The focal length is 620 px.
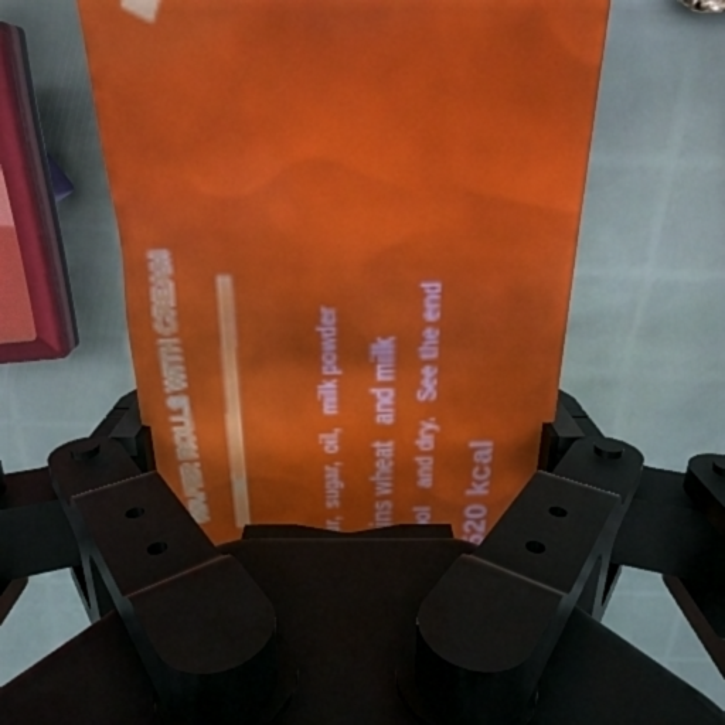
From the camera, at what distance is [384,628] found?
7.3 centimetres

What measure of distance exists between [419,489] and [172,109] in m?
0.08

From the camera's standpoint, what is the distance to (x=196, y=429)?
120 mm

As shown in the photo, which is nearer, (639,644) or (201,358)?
(201,358)

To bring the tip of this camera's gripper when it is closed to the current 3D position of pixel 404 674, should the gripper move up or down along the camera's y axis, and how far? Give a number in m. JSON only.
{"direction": "down", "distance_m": 0.024}

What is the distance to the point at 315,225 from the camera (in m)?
0.11

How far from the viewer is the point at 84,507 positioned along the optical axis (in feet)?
0.28

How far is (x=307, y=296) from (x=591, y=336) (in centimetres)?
15.3

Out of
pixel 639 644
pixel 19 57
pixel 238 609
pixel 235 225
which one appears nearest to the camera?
pixel 238 609

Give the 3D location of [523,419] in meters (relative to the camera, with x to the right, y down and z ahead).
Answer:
(0.032, 0.011, 0.122)

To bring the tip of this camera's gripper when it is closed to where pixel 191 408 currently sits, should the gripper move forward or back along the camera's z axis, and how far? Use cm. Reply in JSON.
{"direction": "back", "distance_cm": 3.8}

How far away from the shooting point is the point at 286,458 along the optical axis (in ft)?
0.41

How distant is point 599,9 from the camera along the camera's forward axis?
96 millimetres

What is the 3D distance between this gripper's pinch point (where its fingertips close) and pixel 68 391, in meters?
0.14

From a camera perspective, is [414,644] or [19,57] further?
[19,57]

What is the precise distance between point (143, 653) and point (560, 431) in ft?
0.27

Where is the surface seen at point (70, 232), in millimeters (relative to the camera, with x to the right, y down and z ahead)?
(-101, -45, 214)

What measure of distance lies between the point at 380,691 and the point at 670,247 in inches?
7.99

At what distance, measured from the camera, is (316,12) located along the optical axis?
0.313 ft

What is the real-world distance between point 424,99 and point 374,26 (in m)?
0.01

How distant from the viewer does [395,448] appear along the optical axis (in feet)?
0.40

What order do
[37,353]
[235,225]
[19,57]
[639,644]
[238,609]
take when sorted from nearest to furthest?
[238,609], [235,225], [19,57], [37,353], [639,644]

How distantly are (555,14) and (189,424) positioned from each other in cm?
9.5

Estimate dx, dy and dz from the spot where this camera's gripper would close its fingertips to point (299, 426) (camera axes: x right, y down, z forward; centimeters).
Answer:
(-0.9, 0.3, -3.6)

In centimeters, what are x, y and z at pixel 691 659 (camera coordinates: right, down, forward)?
(15.5, 14.0, 29.1)

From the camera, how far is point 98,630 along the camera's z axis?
0.07 metres

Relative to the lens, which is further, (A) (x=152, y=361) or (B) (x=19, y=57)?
(B) (x=19, y=57)
